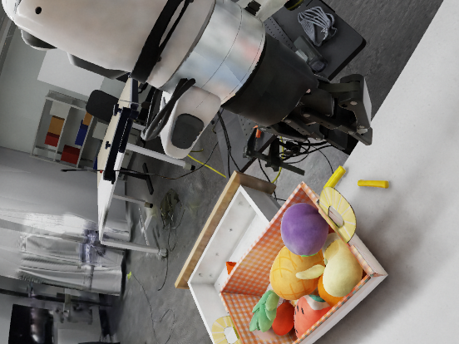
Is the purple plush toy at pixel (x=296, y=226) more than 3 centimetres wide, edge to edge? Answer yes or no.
yes

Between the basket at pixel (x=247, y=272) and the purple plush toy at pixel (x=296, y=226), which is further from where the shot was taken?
the basket

